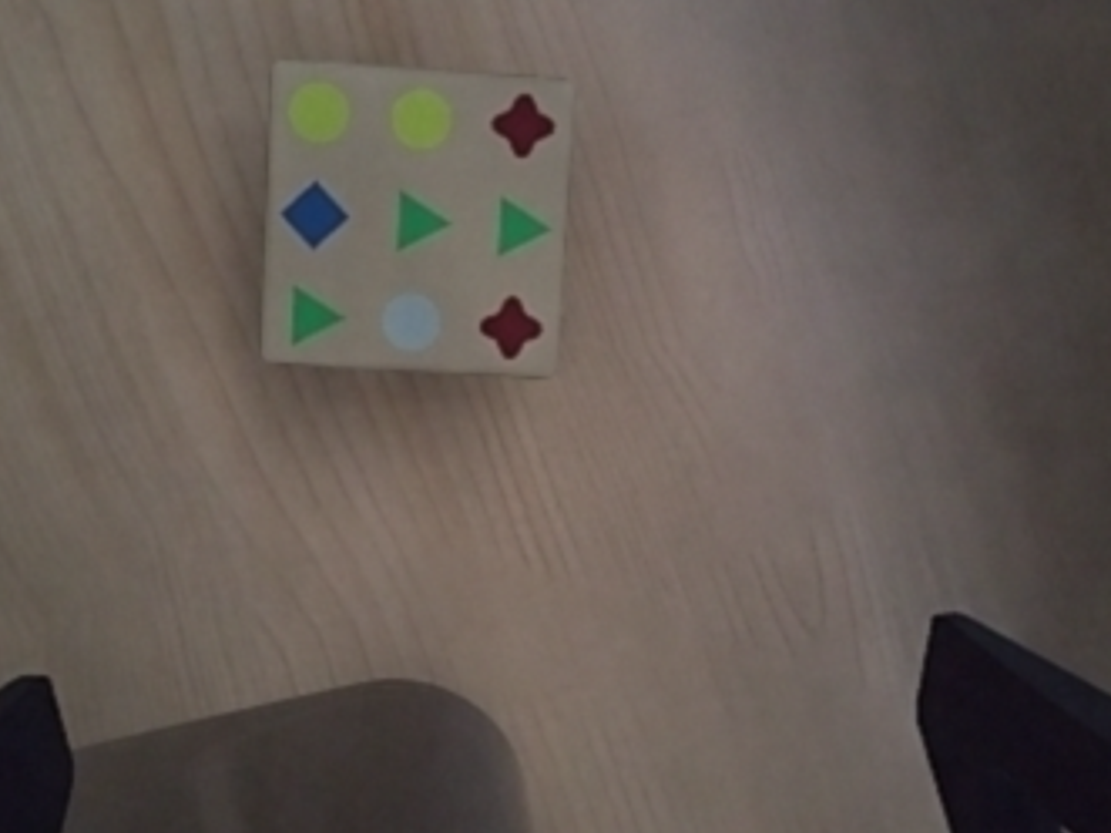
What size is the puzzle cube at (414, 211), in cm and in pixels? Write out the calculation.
Physical size ≈ 5.6 cm
Opposite edges: (405, 372), (424, 67)
Size in pixels = √((424 − 405)² + (372 − 67)²) = 306 px
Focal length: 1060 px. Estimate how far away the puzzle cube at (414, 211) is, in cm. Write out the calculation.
Distance = focal length × physical size / size in pixels = 1060 × 5.6 / 306 = 19.4 cm
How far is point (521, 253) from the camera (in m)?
0.20
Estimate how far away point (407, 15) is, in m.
0.25
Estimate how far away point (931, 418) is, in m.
0.26
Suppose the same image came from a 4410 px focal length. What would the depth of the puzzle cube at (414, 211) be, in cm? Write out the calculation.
Distance = focal length × physical size / size in pixels = 4410 × 5.6 / 306 = 80.7 cm
